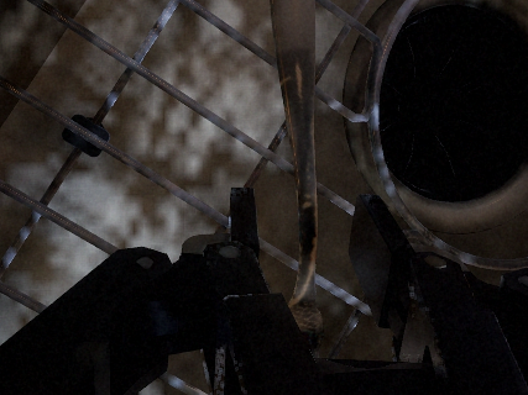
How far apart are the fingertips and the fork? No need to be exact. Tell me briefly. I estimate 2 inches.
Is the gripper going to be short of point 297,58 even after moving 2 inches in the direction it points? No
side-to-side offset of point 37,183 from fingertips
No need to be exact. Tell me briefly. Maybe 4 inches left.
How far from the tips of my gripper is the sink grid rack seen at 90,140? No need to be exact. Tell me briefly. Around 3 inches to the sink grid rack seen at 90,140.
need to line up on point 297,58, how much each way
No need to be exact. Tell me briefly. It needs 0 inches left and 2 inches up.
Give me the range from the camera to point 37,183. No need to be exact. Tell me briefly. It's about 8 inches away.
